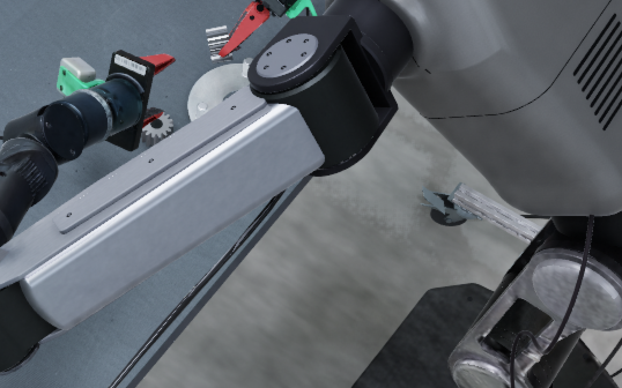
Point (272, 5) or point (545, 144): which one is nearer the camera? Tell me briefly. For point (272, 5) versus point (545, 144), closer to the camera is point (545, 144).
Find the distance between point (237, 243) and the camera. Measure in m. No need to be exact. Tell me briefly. The range from the camera to point (237, 243) is 1.2 meters.
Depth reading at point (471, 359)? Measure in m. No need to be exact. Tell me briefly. The range from the camera to point (471, 359) is 1.8 meters.
